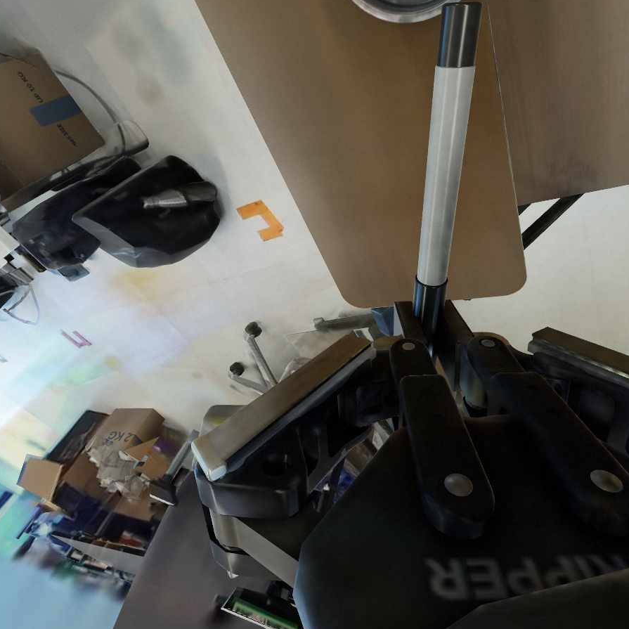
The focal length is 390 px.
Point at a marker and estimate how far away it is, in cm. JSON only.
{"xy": [446, 106], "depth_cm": 10.7}
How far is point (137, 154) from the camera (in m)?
1.35
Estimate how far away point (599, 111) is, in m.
0.31
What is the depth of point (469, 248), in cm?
27.3
